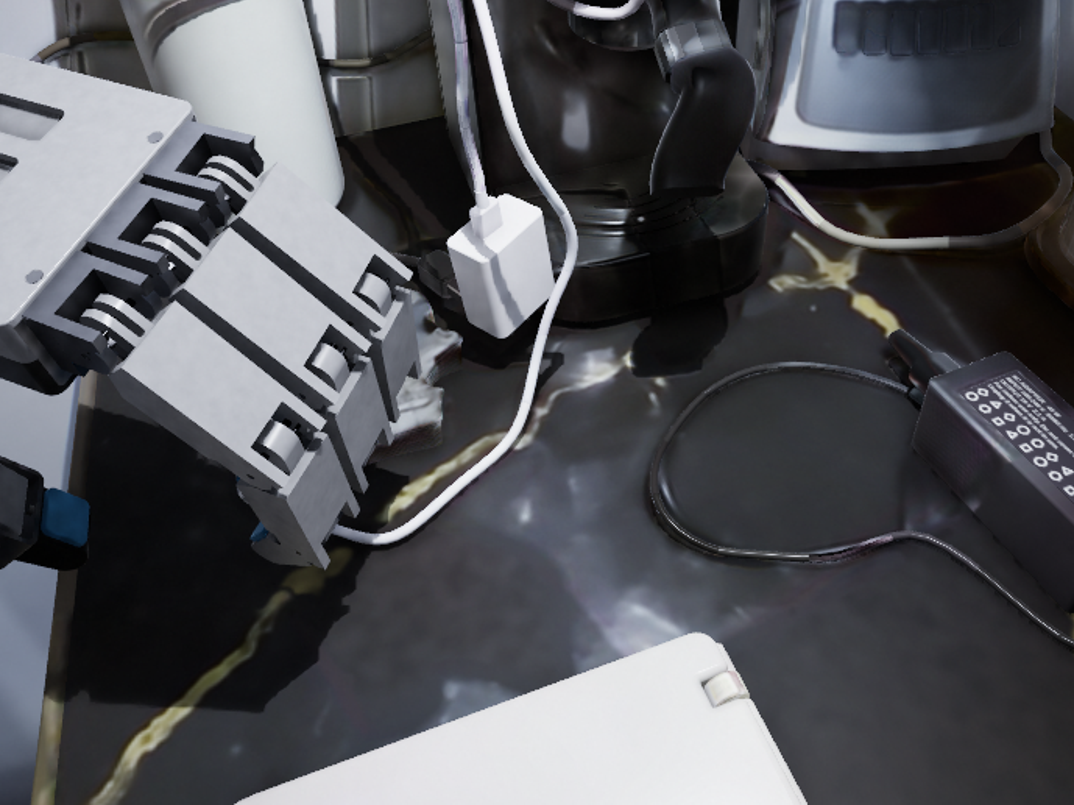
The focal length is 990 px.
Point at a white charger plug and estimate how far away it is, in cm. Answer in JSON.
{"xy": [485, 267], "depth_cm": 45.9}
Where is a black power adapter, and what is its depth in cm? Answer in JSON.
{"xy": [987, 439], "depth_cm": 40.5}
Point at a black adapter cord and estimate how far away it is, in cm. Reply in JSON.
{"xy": [1066, 640], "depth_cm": 38.2}
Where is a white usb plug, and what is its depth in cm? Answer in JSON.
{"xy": [490, 211], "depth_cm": 45.9}
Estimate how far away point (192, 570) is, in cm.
44.0
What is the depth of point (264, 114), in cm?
55.4
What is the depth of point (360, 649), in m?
0.406
